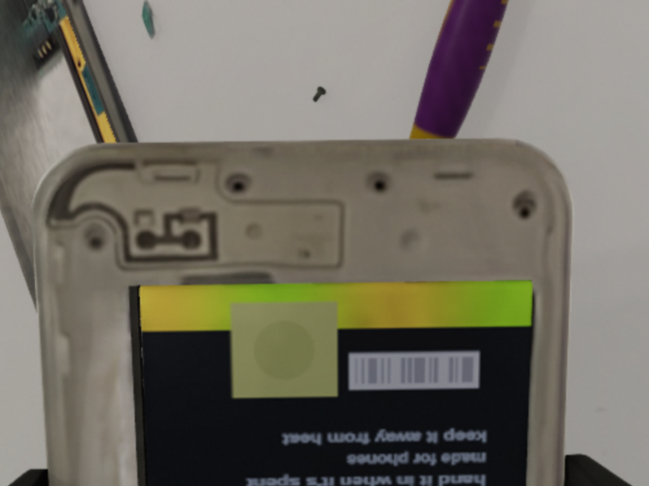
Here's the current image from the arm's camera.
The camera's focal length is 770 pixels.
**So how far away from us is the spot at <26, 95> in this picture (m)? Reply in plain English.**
In camera coordinates, the spot at <26, 95> has a depth of 0.258 metres.

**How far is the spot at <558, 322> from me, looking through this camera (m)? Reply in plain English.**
Along the camera's viewing axis, the spot at <558, 322> is 0.102 metres out.

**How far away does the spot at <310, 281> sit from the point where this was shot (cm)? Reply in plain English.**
From the lens, the spot at <310, 281> is about 10.0 centimetres away.

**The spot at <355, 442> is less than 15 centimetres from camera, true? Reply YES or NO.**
YES

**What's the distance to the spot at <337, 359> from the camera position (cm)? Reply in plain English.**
Looking through the camera, the spot at <337, 359> is about 10.2 centimetres away.

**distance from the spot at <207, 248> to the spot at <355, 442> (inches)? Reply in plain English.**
The distance from the spot at <207, 248> to the spot at <355, 442> is 1.3 inches.

